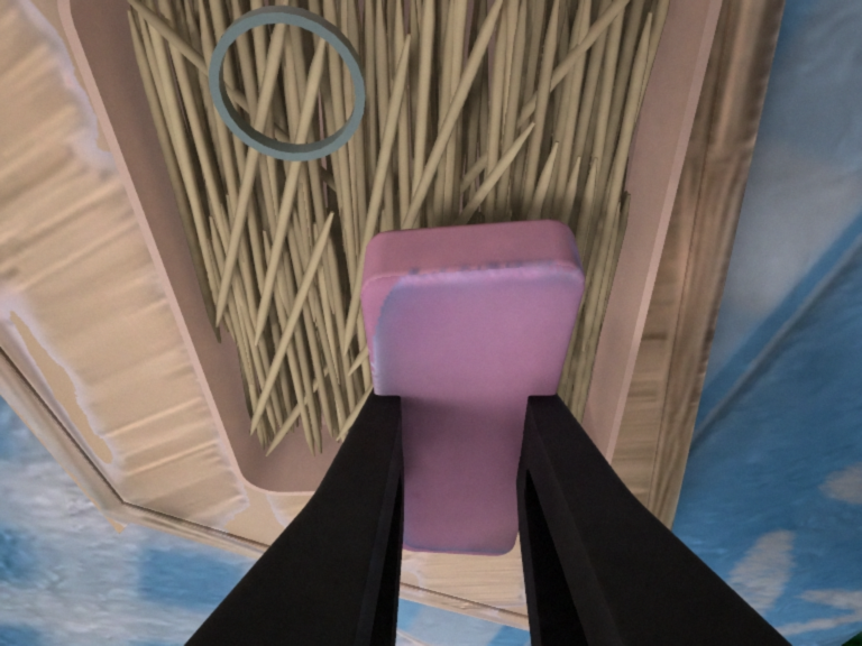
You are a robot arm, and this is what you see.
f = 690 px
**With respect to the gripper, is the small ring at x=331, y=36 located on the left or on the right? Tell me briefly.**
Easy: left.

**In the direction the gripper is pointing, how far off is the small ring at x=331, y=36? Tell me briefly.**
Around 1.4 cm to go.

